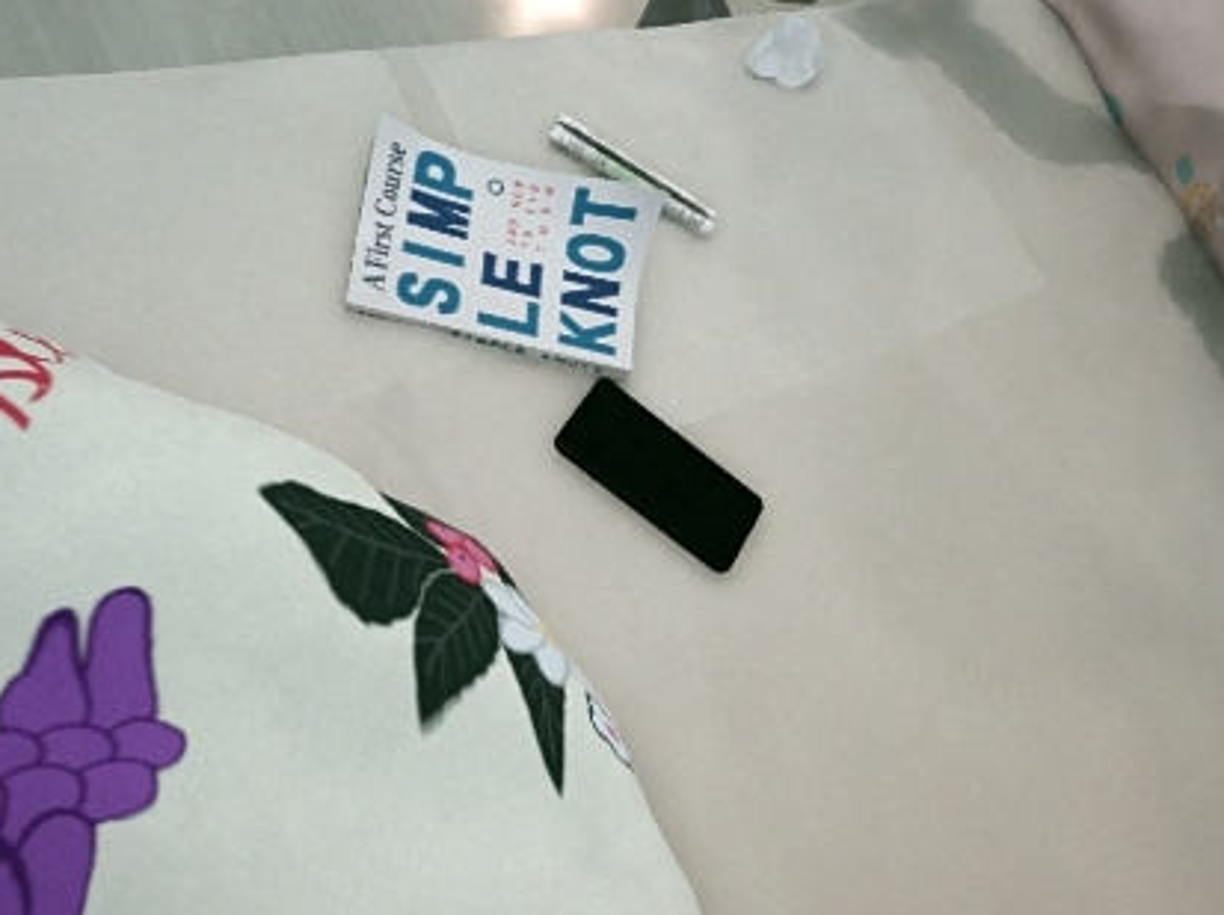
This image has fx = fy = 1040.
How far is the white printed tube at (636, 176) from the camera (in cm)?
81.8
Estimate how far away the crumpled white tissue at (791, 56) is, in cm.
99.0
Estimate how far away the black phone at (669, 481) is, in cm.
73.2
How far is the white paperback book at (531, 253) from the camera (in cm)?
73.7
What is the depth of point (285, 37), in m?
1.319
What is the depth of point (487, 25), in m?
1.469
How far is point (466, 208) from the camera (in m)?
0.732
